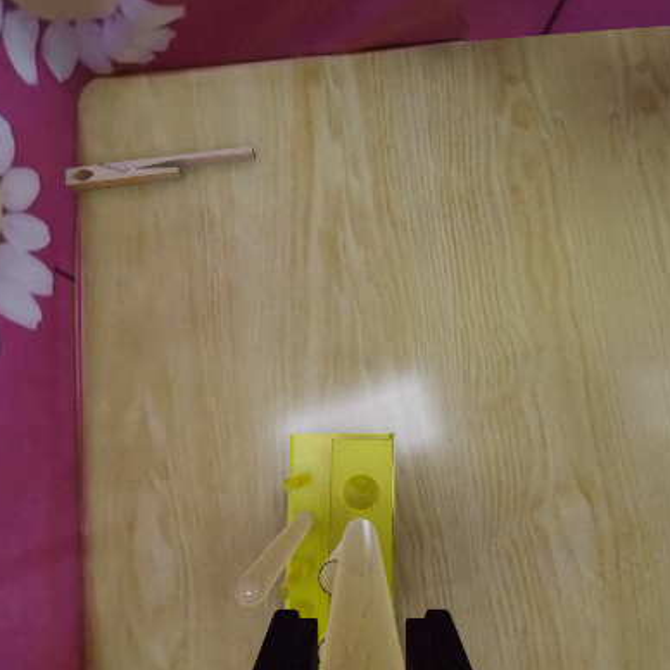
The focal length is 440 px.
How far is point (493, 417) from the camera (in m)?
0.364
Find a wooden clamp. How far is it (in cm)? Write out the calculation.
Location: (170, 171)
Edges: (65, 181), (255, 157)
Size in the image = √((255 - 65)² + (181 - 157)²) = 192 px
True size ≈ 16.6 cm
Distance = focal length · true size / size in the image = 440 · 16.6 / 192 = 38.0 cm
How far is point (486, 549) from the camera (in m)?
0.349
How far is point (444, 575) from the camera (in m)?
0.346
